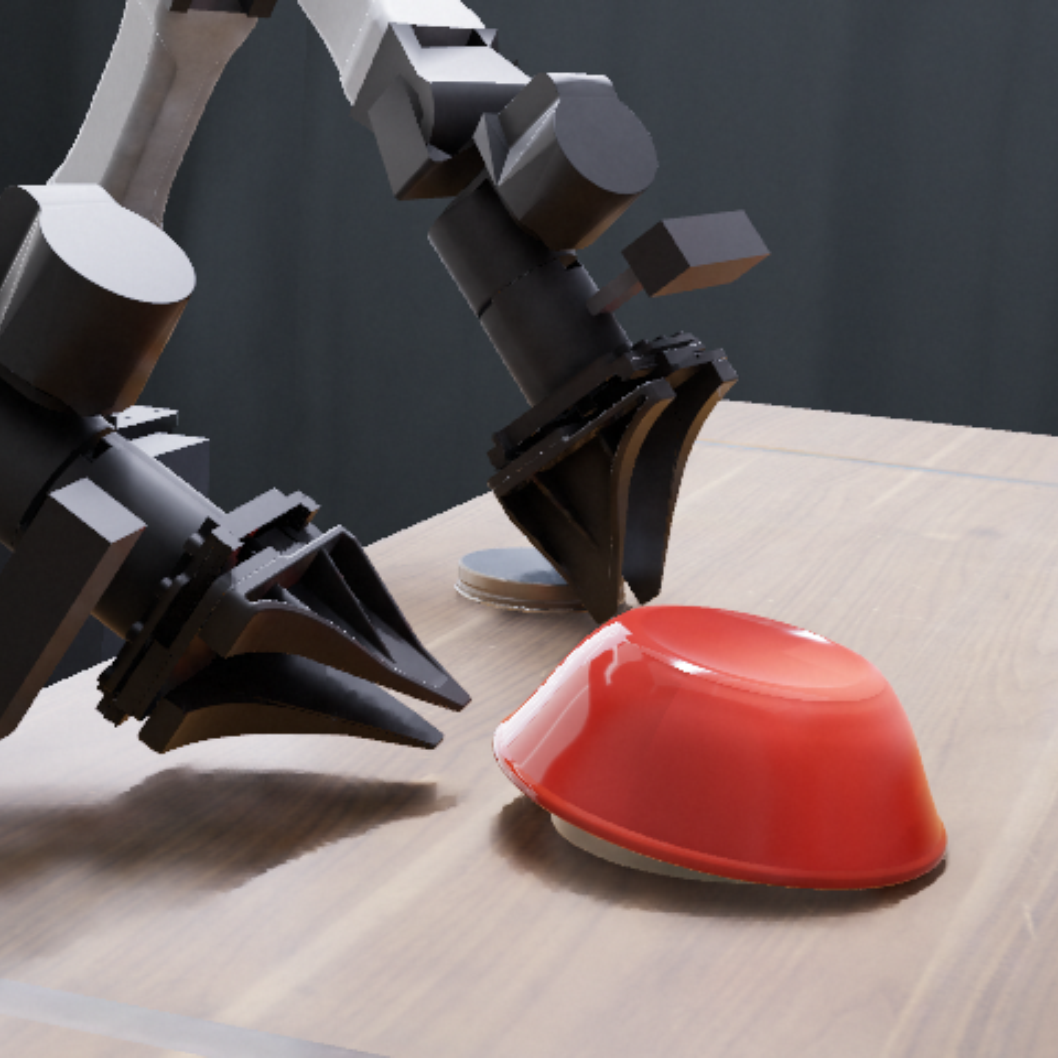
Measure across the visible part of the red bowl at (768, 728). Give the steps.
Actual span ≈ 14.2 cm
Opposite edges: (531, 694), (932, 794)
Span in pixels = √((932 − 531)² + (794 − 694)²) = 413 px
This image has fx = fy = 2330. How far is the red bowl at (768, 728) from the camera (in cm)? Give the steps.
Distance from the camera = focal length × actual span ÷ span in pixels = 2330 × 14.2 ÷ 413 = 80.1 cm
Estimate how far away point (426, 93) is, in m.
1.114
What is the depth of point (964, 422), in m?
2.903
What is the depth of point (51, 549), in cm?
72.5
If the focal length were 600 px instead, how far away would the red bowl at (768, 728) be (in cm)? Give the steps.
Distance from the camera = focal length × actual span ÷ span in pixels = 600 × 14.2 ÷ 413 = 20.6 cm
